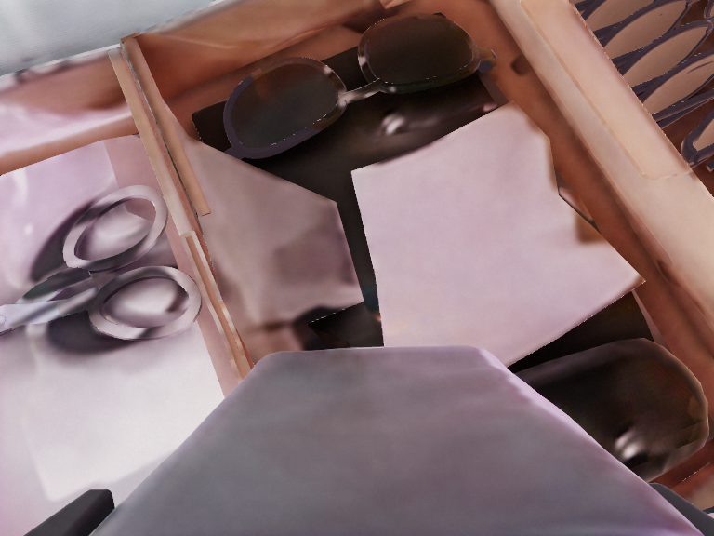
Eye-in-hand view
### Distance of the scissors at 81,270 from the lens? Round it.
Maybe 32 centimeters.

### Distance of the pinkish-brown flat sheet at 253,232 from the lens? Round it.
Maybe 32 centimeters.

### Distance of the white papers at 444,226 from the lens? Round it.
Maybe 33 centimeters.

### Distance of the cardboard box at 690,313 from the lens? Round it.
Maybe 35 centimeters.

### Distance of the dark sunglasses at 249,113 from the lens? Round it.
Maybe 36 centimeters.

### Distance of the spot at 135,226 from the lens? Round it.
Maybe 33 centimeters.

